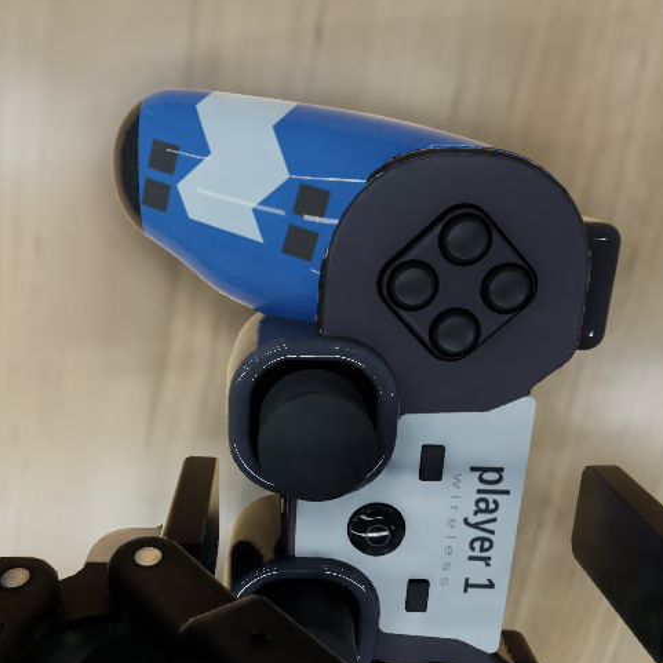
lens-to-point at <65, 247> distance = 16.2 centimeters
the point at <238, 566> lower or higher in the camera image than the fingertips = Lower
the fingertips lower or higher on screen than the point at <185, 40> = Lower
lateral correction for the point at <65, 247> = Left
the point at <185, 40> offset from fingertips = Left: 4.4 centimeters / up: 9.2 centimeters / forward: 1.1 centimeters
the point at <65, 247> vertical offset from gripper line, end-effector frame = Up: 5.0 centimeters
